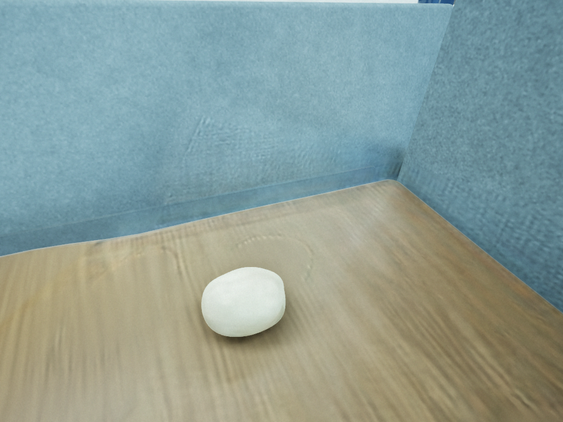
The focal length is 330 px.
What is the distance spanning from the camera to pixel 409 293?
0.237 metres

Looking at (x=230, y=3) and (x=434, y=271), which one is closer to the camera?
(x=434, y=271)

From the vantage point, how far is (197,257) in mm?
252

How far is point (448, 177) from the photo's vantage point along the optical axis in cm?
31.0

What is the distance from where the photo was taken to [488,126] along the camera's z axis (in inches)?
10.44

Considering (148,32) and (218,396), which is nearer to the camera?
(218,396)

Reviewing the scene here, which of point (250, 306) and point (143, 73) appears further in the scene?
point (143, 73)

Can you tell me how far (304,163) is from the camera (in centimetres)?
39.9

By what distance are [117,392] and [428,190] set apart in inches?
12.07

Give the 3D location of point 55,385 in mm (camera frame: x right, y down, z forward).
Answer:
(-119, 92, 176)

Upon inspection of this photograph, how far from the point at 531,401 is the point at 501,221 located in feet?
0.451

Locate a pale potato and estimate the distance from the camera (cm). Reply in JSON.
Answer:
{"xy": [260, 295], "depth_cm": 18.8}

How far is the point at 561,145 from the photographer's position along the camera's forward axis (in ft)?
0.730

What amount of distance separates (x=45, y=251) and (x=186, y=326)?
0.129m

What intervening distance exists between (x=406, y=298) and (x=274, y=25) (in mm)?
293

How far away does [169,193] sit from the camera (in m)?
0.343

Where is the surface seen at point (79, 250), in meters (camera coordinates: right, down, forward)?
(-0.151, 0.030, 0.251)

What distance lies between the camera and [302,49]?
1.190ft
